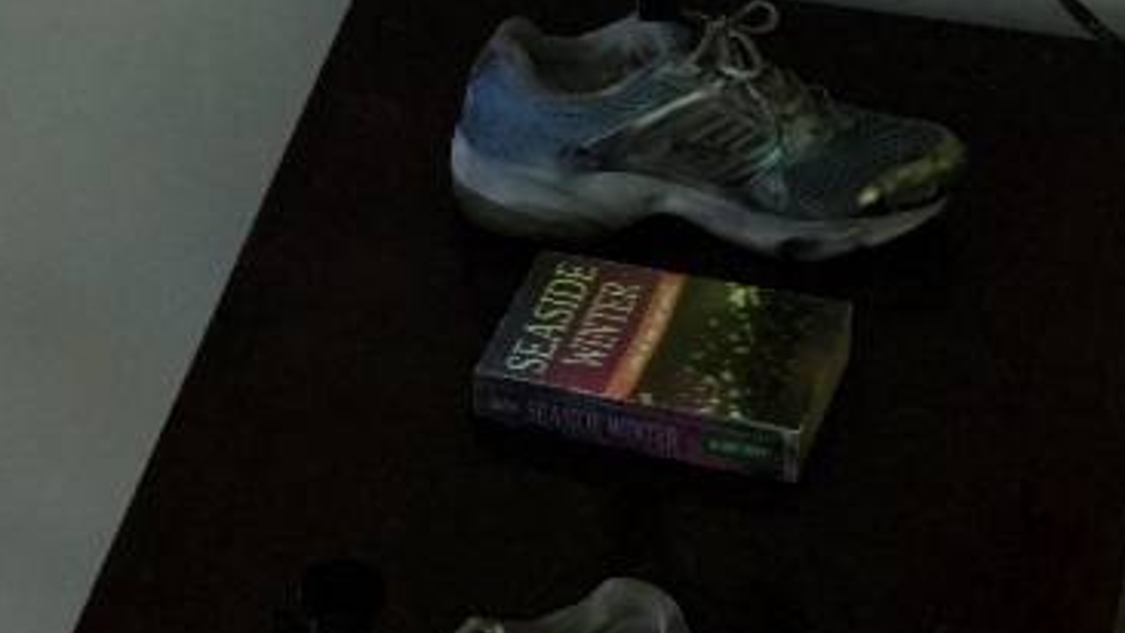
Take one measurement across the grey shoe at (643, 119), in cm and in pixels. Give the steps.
Physical size ≈ 26.4 cm
Endpoints: (461, 106), (964, 144)
Size in pixels = √((964 − 461)² + (144 − 106)²) = 504 px
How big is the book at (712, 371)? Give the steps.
Physical size ≈ 17.2 cm
Endpoints: (498, 330), (832, 395)
Size in pixels = √((832 − 498)² + (395 − 330)²) = 340 px
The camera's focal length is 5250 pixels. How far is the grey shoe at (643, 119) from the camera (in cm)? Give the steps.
Depth = focal length × physical size / size in pixels = 5250 × 26.4 / 504 = 275.0 cm
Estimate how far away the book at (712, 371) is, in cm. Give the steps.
Depth = focal length × physical size / size in pixels = 5250 × 17.2 / 340 = 265.6 cm
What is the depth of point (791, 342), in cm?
264.3
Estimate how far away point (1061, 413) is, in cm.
265.6
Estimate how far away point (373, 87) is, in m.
2.855
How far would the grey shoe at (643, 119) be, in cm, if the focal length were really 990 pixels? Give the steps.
Depth = focal length × physical size / size in pixels = 990 × 26.4 / 504 = 51.9 cm
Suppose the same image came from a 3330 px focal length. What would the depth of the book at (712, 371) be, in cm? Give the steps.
Depth = focal length × physical size / size in pixels = 3330 × 17.2 / 340 = 168.5 cm
